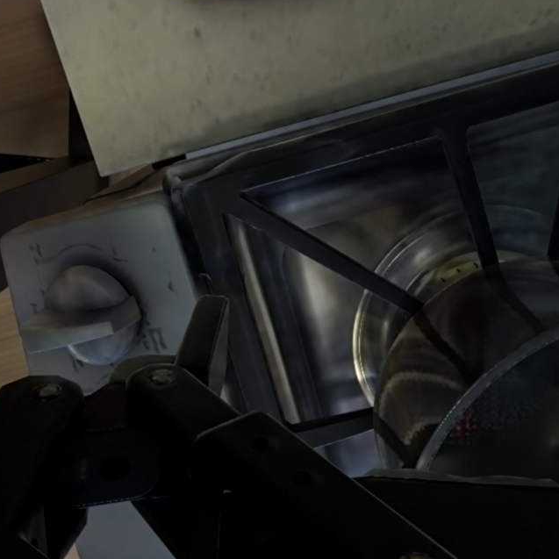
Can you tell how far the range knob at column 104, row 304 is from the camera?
Approx. 31.7 cm.
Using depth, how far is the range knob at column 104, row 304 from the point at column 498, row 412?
Approx. 20.6 cm.
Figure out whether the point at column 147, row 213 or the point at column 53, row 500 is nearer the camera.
The point at column 53, row 500.
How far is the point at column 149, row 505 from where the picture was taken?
Approx. 11.5 cm.
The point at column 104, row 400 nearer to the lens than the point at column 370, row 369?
Yes.
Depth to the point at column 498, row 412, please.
Approx. 32.8 cm.
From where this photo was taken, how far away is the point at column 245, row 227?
Approx. 37.1 cm.
